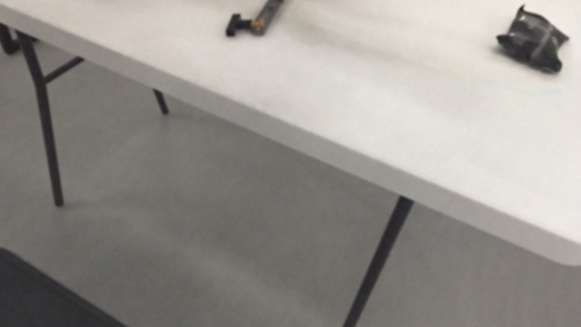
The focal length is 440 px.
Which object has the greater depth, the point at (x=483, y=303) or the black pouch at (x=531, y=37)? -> point at (x=483, y=303)
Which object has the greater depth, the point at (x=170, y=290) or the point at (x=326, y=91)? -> point at (x=170, y=290)
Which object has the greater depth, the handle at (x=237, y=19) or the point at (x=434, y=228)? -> point at (x=434, y=228)
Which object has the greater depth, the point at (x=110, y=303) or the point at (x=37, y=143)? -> point at (x=37, y=143)
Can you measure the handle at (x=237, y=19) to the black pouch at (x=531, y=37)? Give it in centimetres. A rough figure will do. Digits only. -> 40
